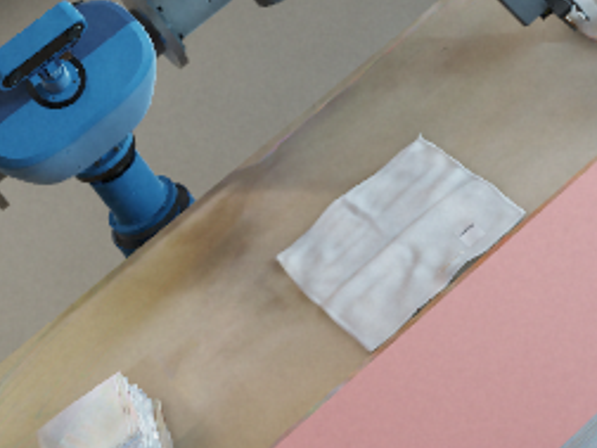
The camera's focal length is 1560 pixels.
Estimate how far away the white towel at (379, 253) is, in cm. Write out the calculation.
Actual size ~ 30.3 cm
Edge pixels: (320, 306), (469, 173)
Size in pixels = sqrt((469 - 320)**2 + (306 - 173)**2) = 200 px
Depth = focal length * actual size / size in pixels = 1560 * 30.3 / 200 = 236.3 cm
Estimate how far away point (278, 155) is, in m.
2.651
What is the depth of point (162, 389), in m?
2.334
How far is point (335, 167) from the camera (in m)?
2.562
